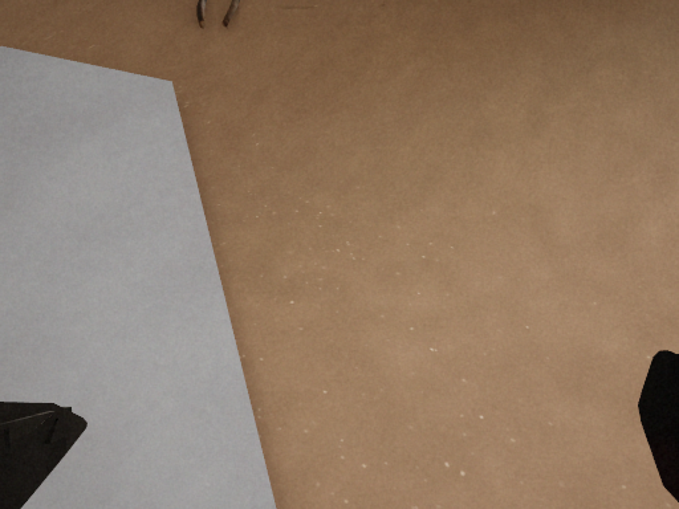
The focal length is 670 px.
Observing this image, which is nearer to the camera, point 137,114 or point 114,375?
point 114,375

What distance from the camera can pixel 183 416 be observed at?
386 mm

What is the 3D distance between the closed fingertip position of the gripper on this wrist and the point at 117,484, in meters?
0.31

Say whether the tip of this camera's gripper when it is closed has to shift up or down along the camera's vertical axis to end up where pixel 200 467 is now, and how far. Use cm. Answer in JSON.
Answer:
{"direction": "down", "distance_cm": 9.4}

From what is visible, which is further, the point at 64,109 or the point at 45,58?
the point at 45,58

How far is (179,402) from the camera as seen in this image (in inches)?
15.47

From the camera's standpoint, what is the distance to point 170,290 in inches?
17.89

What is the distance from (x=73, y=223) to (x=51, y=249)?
2.9 cm

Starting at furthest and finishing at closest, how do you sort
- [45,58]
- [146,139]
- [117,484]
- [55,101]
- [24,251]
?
[45,58], [55,101], [146,139], [24,251], [117,484]

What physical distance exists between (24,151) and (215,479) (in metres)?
0.35

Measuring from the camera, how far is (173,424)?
0.38 m

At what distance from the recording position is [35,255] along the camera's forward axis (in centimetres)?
47.9

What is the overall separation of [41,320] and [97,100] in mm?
263

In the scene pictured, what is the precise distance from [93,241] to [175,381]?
14.4cm

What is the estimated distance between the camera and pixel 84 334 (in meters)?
0.43

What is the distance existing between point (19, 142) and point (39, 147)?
0.02m

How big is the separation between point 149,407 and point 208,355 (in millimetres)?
47

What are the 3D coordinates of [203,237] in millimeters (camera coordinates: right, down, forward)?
(-99, -12, 491)

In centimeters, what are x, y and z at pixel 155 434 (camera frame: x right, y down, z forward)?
(-10.3, 10.1, 37.8)

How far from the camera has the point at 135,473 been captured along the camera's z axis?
362 millimetres

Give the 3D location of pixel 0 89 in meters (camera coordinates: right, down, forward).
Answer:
(-0.320, -0.156, 0.638)

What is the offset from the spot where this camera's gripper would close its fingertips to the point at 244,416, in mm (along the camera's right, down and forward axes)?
(-57, 72, 294)

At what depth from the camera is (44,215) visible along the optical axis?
0.51 meters

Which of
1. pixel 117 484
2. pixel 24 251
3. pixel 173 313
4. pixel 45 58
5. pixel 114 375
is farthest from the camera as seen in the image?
pixel 45 58

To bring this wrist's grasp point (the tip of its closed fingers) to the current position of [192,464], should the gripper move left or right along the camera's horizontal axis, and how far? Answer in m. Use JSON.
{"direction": "left", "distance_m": 0.082}

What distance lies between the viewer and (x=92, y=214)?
510 mm
